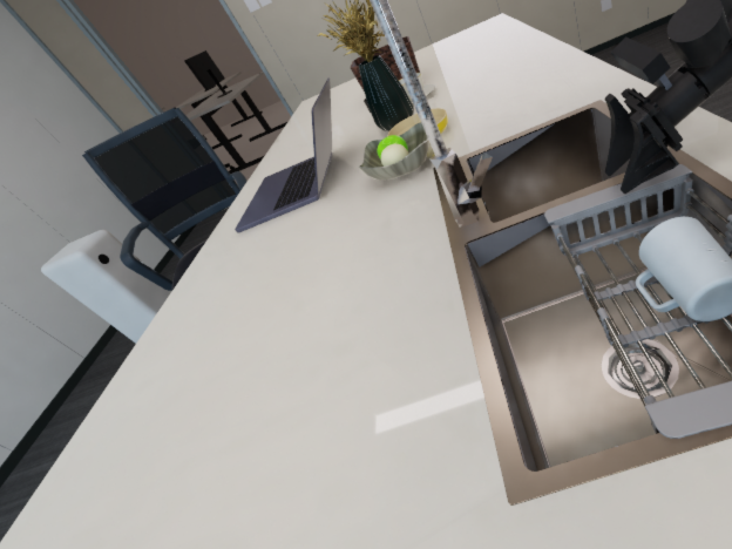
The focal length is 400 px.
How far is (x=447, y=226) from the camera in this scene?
720mm

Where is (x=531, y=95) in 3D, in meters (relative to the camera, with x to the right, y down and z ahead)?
(0.452, -0.484, 0.995)

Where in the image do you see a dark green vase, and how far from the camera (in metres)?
(375,78), 1.184 metres

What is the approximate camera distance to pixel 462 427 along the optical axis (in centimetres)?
42.5

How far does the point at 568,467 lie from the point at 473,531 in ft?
0.331

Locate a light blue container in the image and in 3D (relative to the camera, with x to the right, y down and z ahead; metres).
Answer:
[712,273], at (0.389, 0.000, 0.377)

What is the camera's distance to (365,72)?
1188 mm

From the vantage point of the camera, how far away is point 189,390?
2.423 ft

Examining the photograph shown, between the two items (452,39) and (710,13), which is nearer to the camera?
(710,13)

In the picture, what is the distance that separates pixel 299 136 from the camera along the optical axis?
5.755 feet

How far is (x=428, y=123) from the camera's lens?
1.969 ft

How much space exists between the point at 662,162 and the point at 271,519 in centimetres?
65.8

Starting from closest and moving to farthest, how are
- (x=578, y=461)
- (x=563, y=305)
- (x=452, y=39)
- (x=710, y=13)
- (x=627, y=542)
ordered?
1. (x=627, y=542)
2. (x=578, y=461)
3. (x=710, y=13)
4. (x=563, y=305)
5. (x=452, y=39)

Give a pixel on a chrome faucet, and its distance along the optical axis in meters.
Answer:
(452, 187), 0.651 meters

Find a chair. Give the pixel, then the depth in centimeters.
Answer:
[130, 261], 202.1 centimeters

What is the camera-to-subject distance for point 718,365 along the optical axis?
19.19 inches

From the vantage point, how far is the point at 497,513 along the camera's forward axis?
348 mm

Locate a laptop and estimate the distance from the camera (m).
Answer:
(266,201), 1.253 m

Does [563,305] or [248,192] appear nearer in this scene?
[563,305]

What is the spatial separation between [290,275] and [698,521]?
2.449 ft

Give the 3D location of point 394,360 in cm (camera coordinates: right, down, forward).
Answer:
(4.7, 11.4, 54.9)

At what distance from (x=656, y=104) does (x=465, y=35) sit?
1.794m
